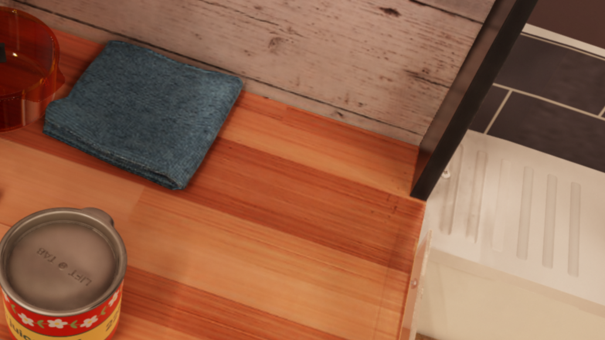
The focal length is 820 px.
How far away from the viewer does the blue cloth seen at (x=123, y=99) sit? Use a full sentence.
The camera sees the blue cloth seen at (x=123, y=99) at a depth of 54.8 centimeters.
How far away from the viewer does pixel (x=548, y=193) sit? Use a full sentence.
The camera sees pixel (x=548, y=193) at a depth of 59.4 centimeters.
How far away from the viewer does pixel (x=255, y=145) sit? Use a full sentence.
The camera sees pixel (x=255, y=145) at a depth of 56.3 centimeters.
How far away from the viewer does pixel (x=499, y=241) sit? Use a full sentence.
The camera sees pixel (x=499, y=241) at a depth of 55.7 centimeters.
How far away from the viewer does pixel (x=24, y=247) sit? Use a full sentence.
The camera sees pixel (x=24, y=247) at a depth of 41.8 centimeters.
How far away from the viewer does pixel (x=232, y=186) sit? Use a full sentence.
The camera sees pixel (x=232, y=186) at a depth of 53.7 centimeters.
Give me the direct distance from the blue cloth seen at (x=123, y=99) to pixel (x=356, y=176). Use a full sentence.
In the real scene, the blue cloth seen at (x=123, y=99) and pixel (x=356, y=176) are separated by 16.6 centimeters, point to point.
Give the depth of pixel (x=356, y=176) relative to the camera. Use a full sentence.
The distance between the camera and pixel (x=356, y=176) comes out to 56.5 centimeters.
